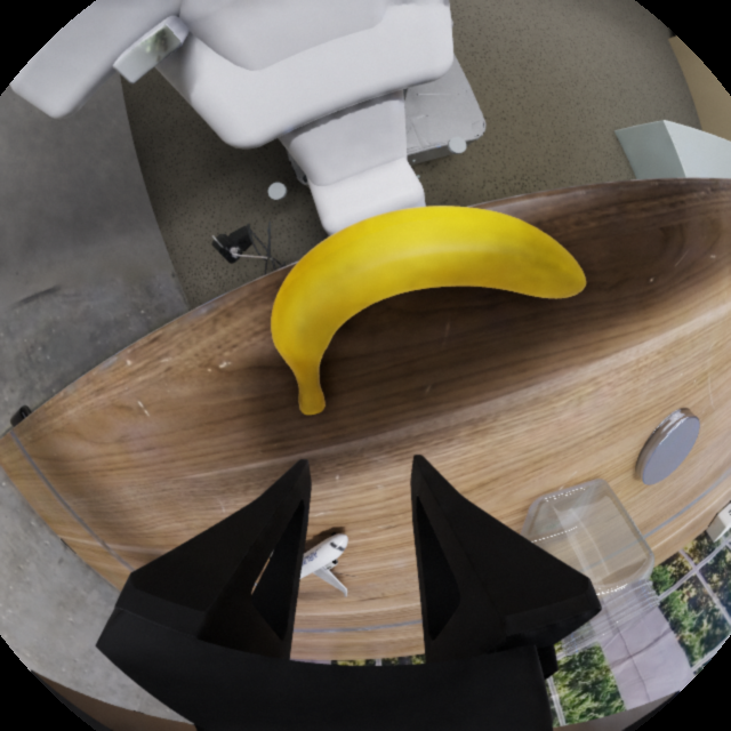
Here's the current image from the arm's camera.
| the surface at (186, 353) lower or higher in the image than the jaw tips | Higher. |
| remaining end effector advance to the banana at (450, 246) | 3.4cm. |
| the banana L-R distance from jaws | Right by 3.3cm. |
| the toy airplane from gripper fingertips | 15.4cm. |
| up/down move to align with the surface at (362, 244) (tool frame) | Up by 7.5cm. |
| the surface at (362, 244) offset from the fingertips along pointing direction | 3.6cm. |
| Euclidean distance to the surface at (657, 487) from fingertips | 37.6cm. |
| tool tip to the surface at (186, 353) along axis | 6.8cm. |
